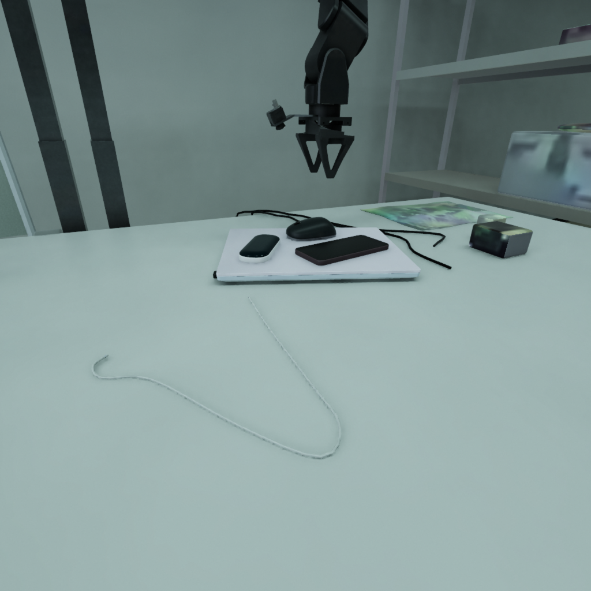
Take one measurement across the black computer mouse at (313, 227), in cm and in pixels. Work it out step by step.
True span ≈ 9.1 cm
Edges: (286, 231), (333, 225)
Apparent span = √((333 - 286)² + (231 - 225)²) = 47 px
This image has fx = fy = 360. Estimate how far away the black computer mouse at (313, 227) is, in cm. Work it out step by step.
Distance = focal length × true span / apparent span = 360 × 9.1 / 47 = 69.7 cm
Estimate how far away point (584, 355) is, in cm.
38.4
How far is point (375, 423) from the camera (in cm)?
29.3
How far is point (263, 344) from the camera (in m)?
0.40
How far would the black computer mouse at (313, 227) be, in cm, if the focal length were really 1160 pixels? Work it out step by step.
Distance = focal length × true span / apparent span = 1160 × 9.1 / 47 = 224.6 cm
